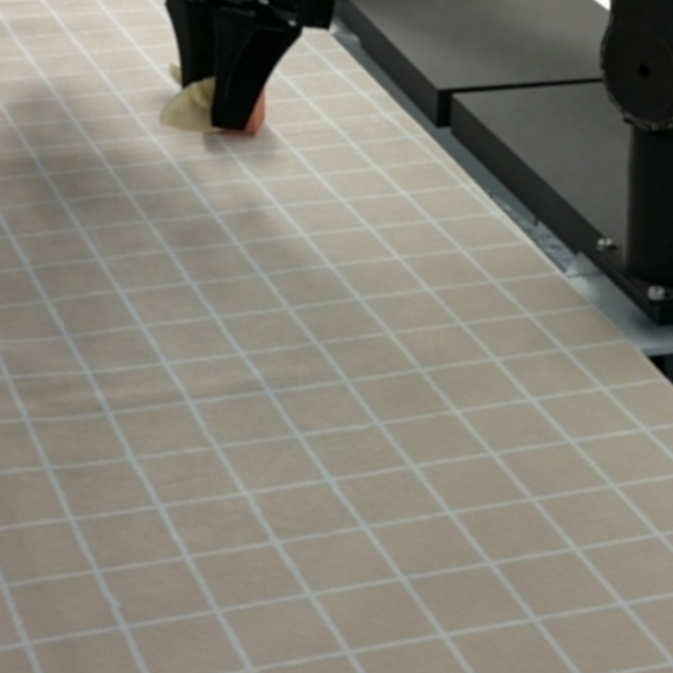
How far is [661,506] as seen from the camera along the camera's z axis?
100.2 cm

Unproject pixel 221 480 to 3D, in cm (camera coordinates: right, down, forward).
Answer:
(-5.1, 6.5, 102.4)

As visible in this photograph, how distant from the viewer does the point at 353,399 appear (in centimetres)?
110.1

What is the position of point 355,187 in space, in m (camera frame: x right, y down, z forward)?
(0.011, -0.090, 1.368)

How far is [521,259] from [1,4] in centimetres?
61.0

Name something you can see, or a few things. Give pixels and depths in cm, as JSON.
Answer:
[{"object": "dumpling", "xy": [191, 107], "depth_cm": 134.3}]

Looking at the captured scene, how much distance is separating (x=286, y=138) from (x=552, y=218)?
206mm

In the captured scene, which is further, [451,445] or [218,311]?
[218,311]

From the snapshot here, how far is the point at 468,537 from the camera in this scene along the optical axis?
0.976m

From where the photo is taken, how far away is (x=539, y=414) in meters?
1.086

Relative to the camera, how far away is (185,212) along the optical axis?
1327 millimetres

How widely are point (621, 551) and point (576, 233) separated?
1.187ft

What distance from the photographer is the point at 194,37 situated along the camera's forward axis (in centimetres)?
134.4

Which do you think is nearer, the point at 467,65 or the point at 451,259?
the point at 451,259

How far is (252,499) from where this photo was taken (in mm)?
1008

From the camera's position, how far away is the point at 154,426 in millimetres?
1073

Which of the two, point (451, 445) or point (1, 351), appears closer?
point (451, 445)

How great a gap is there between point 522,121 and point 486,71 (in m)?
0.101
